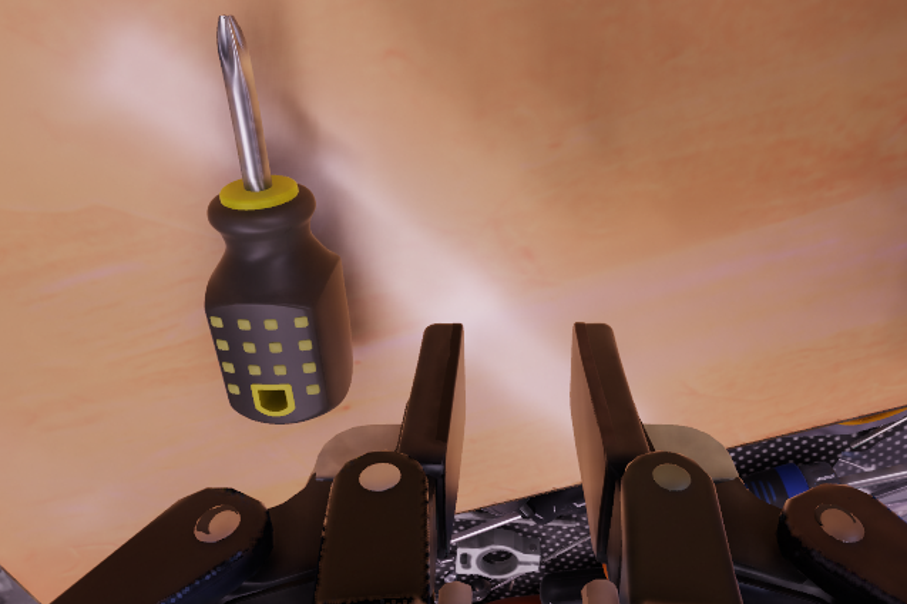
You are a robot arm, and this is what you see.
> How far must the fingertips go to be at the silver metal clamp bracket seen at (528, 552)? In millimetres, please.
313 mm
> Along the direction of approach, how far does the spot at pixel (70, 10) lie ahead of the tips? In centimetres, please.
5.4 cm
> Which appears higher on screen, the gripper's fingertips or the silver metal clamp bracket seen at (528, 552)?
the gripper's fingertips
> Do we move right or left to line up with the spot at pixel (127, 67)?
left
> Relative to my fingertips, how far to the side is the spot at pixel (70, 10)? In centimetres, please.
10.0 cm to the left
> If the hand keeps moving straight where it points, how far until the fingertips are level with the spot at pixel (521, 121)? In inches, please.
2.1 in
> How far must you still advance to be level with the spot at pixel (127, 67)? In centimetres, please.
5.4 cm
